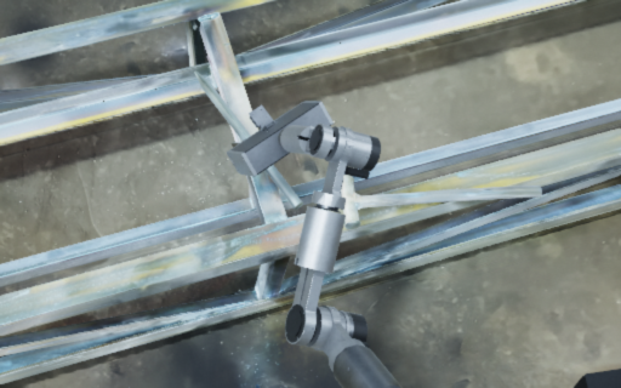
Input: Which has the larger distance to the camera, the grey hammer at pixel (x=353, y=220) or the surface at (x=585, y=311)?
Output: It would be the surface at (x=585, y=311).
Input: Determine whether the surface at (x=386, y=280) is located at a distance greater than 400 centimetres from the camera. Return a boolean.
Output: False
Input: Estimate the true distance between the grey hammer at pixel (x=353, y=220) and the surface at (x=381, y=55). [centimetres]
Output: About 73 centimetres, straight-line.
